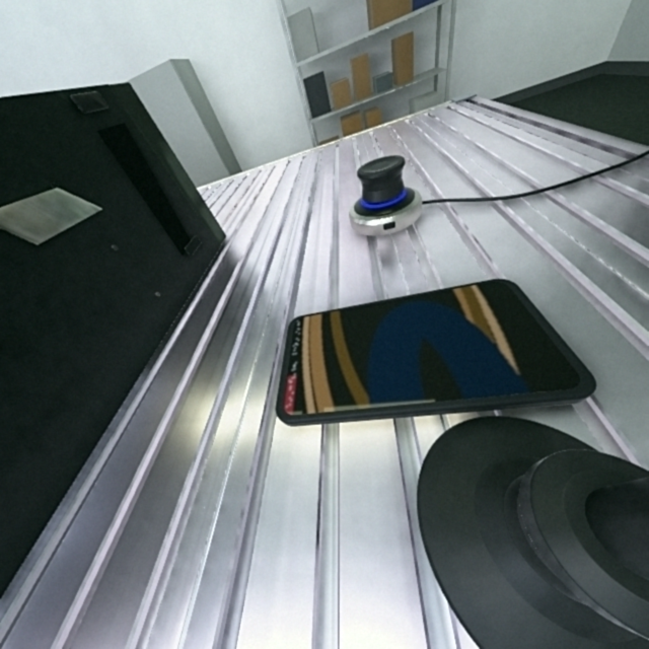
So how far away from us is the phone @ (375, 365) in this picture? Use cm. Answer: 13.7
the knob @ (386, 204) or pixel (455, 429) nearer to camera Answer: pixel (455, 429)
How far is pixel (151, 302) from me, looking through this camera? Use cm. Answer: 22.3
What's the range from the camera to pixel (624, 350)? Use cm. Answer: 11.6
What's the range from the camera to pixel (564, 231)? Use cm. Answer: 17.8
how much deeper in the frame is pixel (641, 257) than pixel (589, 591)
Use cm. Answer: 10.8
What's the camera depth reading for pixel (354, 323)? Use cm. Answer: 16.2
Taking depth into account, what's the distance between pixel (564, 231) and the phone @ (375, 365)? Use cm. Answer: 18.5
